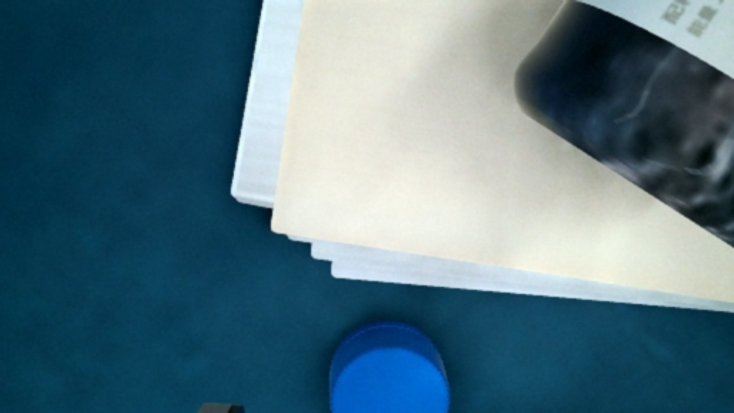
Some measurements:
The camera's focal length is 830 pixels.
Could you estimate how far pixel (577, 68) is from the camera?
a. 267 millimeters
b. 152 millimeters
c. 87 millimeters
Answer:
b
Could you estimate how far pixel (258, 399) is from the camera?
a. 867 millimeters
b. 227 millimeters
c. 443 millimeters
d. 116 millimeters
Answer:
b
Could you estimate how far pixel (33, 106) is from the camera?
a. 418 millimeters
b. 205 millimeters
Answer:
b
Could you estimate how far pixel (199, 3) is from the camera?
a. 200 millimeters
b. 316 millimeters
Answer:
a
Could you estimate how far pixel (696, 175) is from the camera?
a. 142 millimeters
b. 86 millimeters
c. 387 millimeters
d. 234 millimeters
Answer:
a
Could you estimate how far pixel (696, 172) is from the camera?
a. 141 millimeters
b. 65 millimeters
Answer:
a
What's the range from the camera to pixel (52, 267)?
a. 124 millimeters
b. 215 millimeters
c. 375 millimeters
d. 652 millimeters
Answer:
b
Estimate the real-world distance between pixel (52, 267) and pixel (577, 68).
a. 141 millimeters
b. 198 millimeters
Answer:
a
